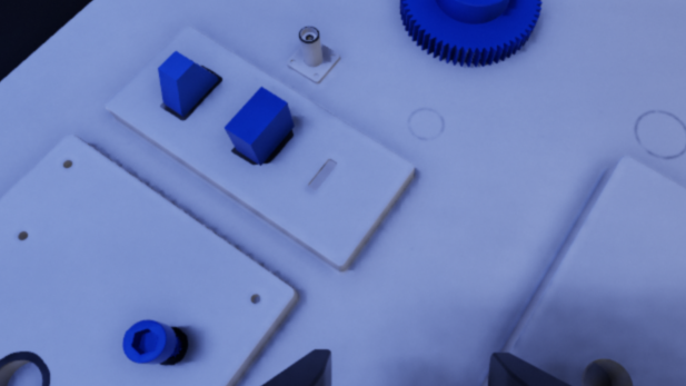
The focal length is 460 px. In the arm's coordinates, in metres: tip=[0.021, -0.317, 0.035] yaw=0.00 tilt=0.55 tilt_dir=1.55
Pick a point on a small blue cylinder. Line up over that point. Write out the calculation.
Small blue cylinder: pixel (142, 339)
Spot straight below the gripper: (396, 376)
Gap right in the image ≈ -0.079 m
Gap up in the image ≈ 0.010 m
Image right, in the arm's axes = (cos(yaw), sin(yaw)) = (cos(0.00), sin(0.00)) = (1.000, 0.000)
Image up, in the arm's axes = (-sin(yaw), cos(yaw)) = (0.000, 1.000)
Move = gap right · image right + gap up · image up = -0.079 · (1.000, 0.000) + 0.010 · (0.000, 1.000) = (-0.079, 0.010) m
Goal = tip + move = (0.021, -0.317) + (-0.079, 0.010) = (-0.058, -0.307) m
Distance to move = √((-0.079)² + 0.010²) = 0.080 m
Lined up before the move (within 0.02 m)? 0.080 ≥ 0.02, so no
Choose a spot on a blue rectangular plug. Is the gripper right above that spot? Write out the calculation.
Blue rectangular plug: pixel (254, 118)
Spot straight below the gripper: (396, 376)
Gap right in the image ≈ -0.052 m
Gap up in the image ≈ 0.087 m
Image right, in the arm's axes = (cos(yaw), sin(yaw)) = (cos(0.00), sin(0.00)) = (1.000, 0.000)
Image up, in the arm's axes = (-sin(yaw), cos(yaw)) = (0.000, 1.000)
Move = gap right · image right + gap up · image up = -0.052 · (1.000, 0.000) + 0.087 · (0.000, 1.000) = (-0.052, 0.087) m
Goal = tip + move = (0.021, -0.317) + (-0.052, 0.087) = (-0.031, -0.230) m
Distance to move = √((-0.052)² + 0.087²) = 0.101 m
Lined up (within 0.02 m)? 0.101 ≥ 0.02, so no
